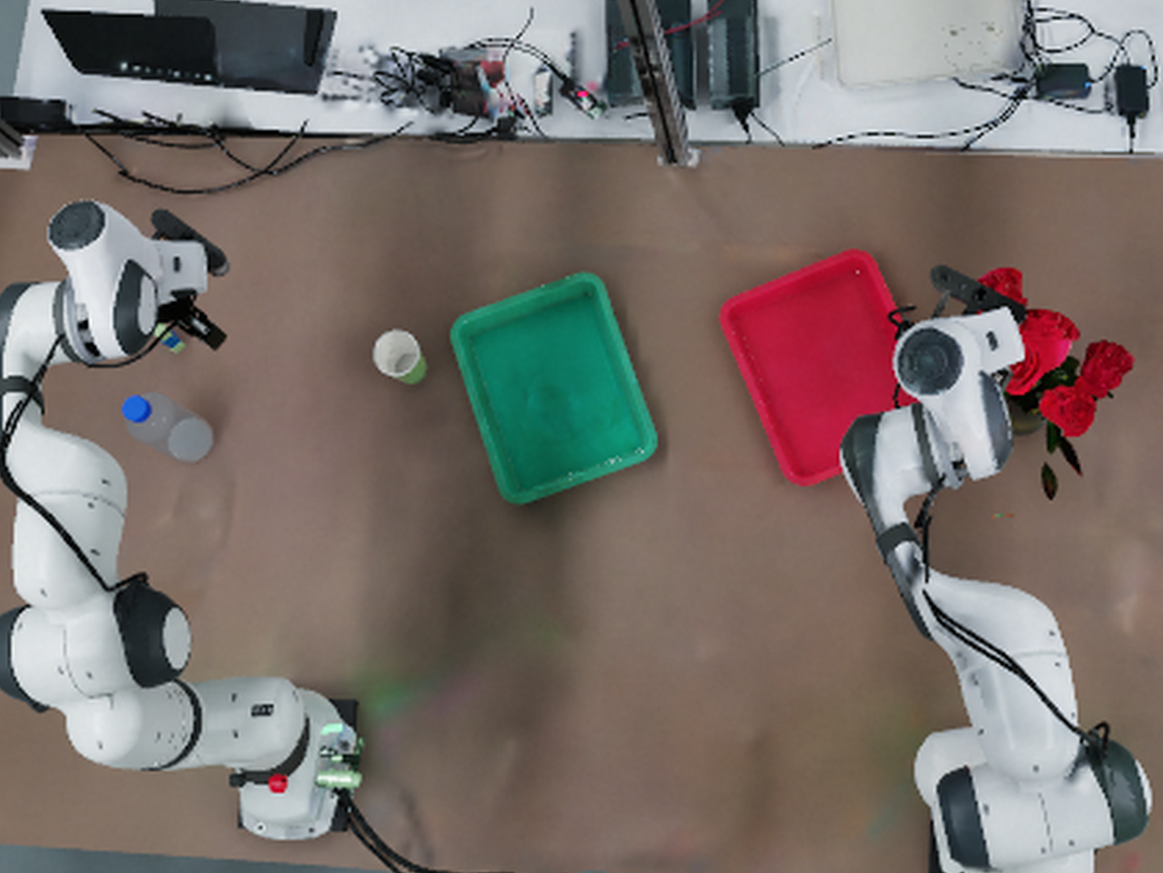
Quick one: depth of the white rectangular container at (882, 6) in metres? Format: JSON -> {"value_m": 2.52}
Quick one: depth of the power supply at (741, 78) in metres? Format: JSON -> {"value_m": 2.47}
Quick one: depth of the clear plastic bottle in metres? Format: JSON -> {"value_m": 2.33}
